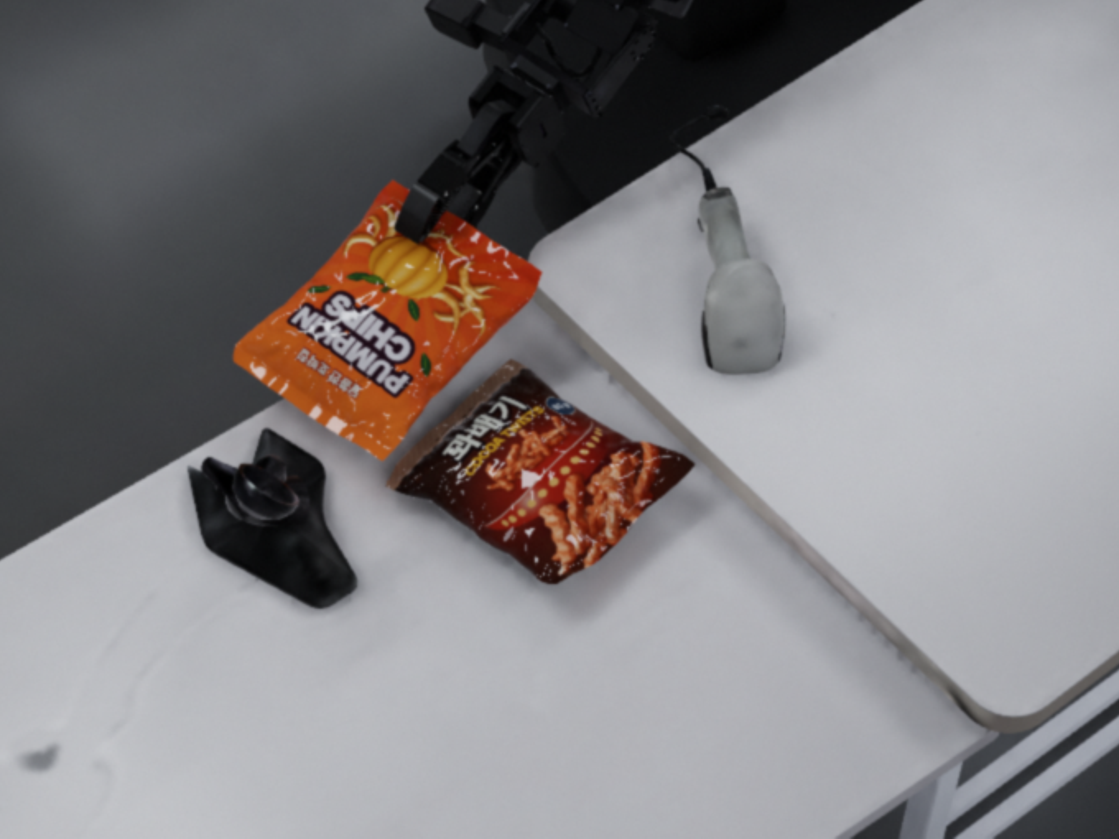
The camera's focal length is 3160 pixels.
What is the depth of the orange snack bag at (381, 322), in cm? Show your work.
Real size ≈ 21.4 cm
Opposite edges: (302, 411), (470, 225)
Size in the image = √((470 - 302)² + (411 - 225)²) = 251 px
Distance from the camera = focal length · real size / size in the image = 3160 · 21.4 / 251 = 269.4 cm
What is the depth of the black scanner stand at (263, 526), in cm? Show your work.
Real size ≈ 10.0 cm
Opposite edges: (206, 544), (323, 509)
Size in the image = √((323 - 206)² + (544 - 509)²) = 122 px
Distance from the camera = focal length · real size / size in the image = 3160 · 10.0 / 122 = 259.0 cm
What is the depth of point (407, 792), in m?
2.431
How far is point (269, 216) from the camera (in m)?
3.725
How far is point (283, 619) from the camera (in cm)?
253.0
